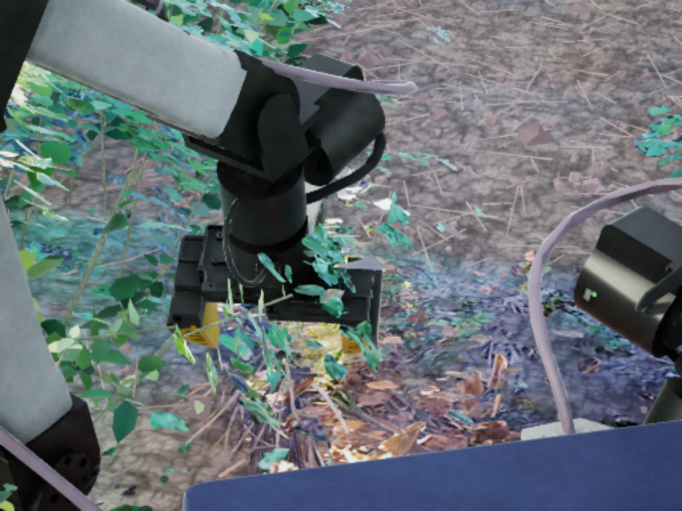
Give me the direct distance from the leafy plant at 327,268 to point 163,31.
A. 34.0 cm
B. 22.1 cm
B
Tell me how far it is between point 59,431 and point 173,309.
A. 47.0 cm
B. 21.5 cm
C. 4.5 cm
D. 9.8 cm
B
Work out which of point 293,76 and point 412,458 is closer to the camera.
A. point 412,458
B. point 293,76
A
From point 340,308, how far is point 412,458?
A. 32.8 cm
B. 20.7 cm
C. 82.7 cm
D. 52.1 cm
A
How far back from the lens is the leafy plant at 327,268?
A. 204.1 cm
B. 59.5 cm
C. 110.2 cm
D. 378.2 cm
C
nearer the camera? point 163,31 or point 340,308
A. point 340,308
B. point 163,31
B
